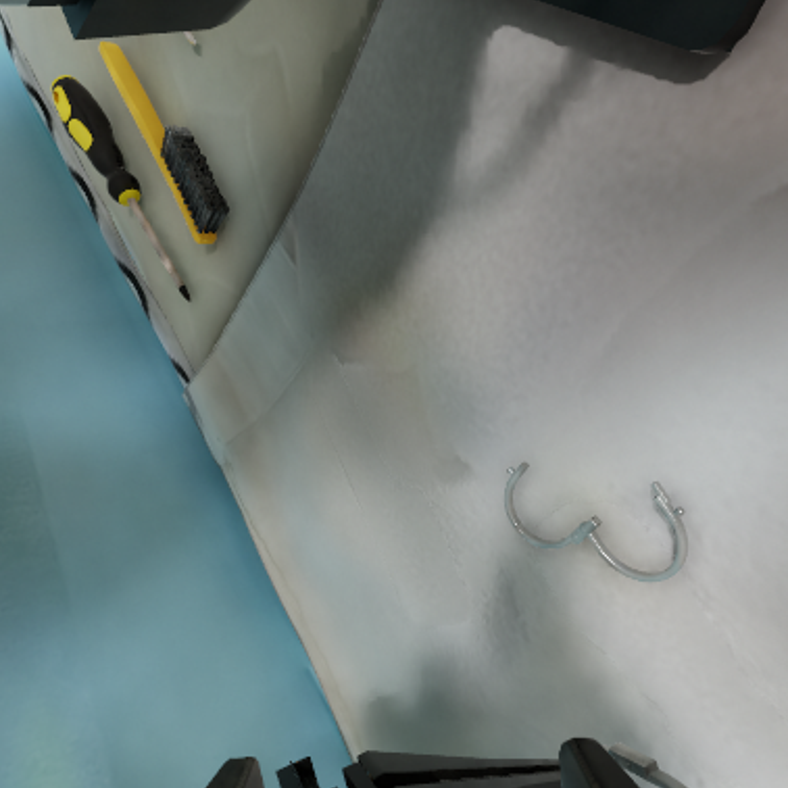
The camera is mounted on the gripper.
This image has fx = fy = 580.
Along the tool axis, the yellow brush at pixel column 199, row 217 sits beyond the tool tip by thirty-five centimetres.
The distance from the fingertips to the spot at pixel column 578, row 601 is twenty centimetres.
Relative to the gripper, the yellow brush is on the left.
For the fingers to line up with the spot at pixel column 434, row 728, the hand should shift three centimetres right.
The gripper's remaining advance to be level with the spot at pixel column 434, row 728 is twenty centimetres.
